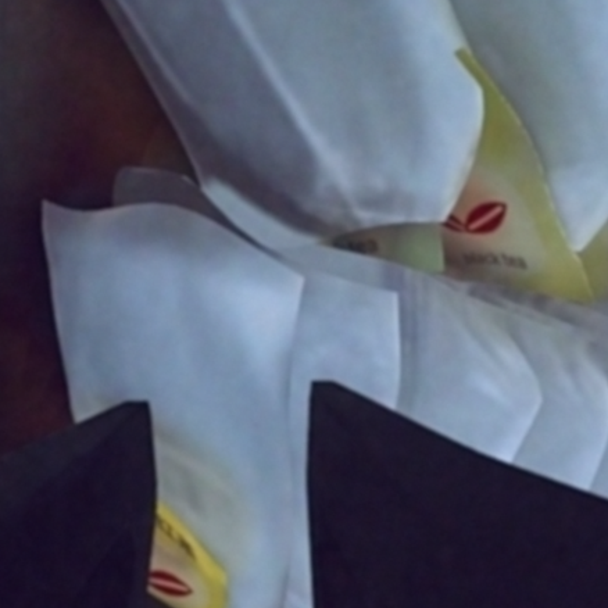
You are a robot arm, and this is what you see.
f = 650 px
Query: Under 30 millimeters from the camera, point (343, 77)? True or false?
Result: False
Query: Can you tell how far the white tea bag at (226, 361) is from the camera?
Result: 67 millimeters
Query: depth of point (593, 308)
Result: 79 millimeters
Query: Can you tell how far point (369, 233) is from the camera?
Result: 76 millimeters
